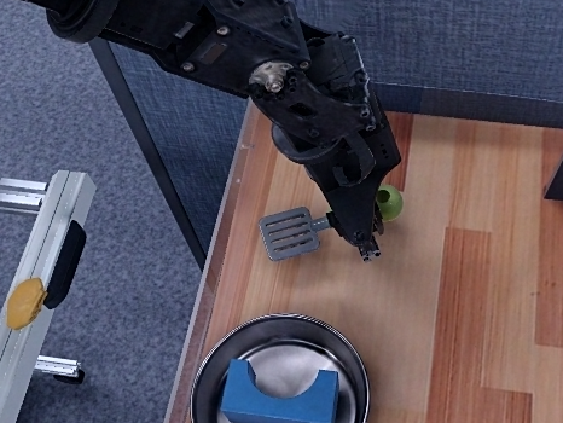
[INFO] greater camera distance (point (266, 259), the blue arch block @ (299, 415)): point (266, 259)
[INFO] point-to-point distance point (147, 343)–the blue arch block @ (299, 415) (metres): 0.742
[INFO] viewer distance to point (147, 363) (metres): 1.053
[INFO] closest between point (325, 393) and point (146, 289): point (325, 393)
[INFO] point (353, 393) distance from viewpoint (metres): 0.397
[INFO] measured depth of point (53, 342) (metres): 1.086
